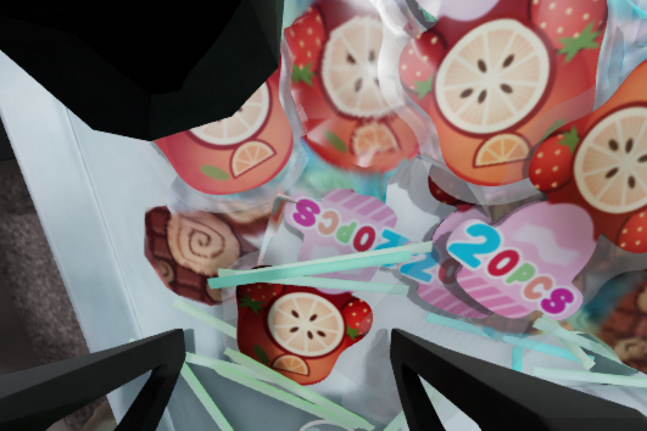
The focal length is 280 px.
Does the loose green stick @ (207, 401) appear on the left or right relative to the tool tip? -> left
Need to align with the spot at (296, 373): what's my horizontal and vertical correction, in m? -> right by 0.003 m; down by 0.020 m
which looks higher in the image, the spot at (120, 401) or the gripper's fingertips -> the gripper's fingertips
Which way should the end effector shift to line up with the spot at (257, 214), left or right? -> left
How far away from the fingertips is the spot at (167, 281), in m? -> 0.060 m
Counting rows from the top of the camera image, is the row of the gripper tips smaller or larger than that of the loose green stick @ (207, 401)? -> smaller
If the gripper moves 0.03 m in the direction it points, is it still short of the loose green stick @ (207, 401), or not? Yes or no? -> no
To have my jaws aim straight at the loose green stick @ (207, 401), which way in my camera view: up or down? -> down
